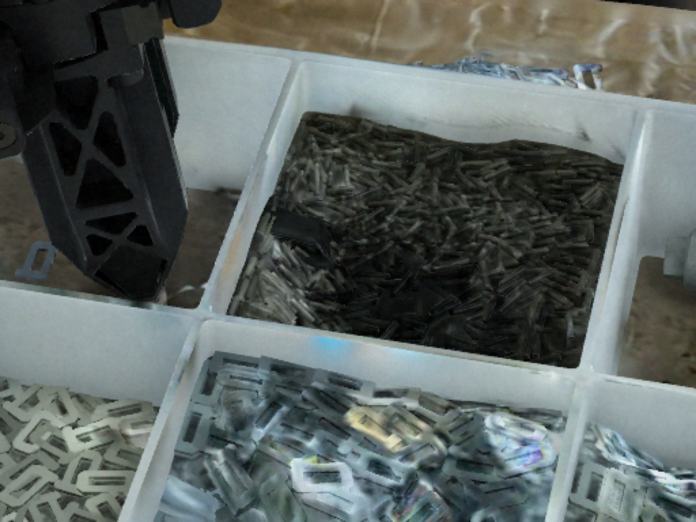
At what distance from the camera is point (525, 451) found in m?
0.493

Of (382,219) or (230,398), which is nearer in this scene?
(230,398)

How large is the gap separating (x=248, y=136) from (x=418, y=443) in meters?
0.111

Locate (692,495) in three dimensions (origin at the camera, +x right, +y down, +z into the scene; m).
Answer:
(0.065, 0.044, 0.495)

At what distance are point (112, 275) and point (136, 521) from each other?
83 millimetres

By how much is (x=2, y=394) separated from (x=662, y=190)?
0.149 metres

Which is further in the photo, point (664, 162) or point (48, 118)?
point (664, 162)

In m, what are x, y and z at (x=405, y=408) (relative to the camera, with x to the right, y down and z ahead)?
(0.011, 0.028, 0.506)

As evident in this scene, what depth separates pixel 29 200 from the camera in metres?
0.593

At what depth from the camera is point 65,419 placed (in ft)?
1.718

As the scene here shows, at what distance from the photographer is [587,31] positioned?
64.0 cm

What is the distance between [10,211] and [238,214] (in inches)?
3.19

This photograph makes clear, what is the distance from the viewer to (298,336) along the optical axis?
50.5 cm

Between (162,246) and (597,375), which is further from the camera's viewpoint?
(162,246)

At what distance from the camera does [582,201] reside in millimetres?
548

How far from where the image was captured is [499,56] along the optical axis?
0.634 meters

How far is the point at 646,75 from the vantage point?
24.73 inches

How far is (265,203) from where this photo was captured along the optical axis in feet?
1.798

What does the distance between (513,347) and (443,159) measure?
59 millimetres

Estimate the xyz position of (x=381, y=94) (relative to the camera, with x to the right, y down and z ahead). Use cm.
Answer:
(0.7, -3.6, 56.7)

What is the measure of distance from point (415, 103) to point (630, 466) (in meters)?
0.109
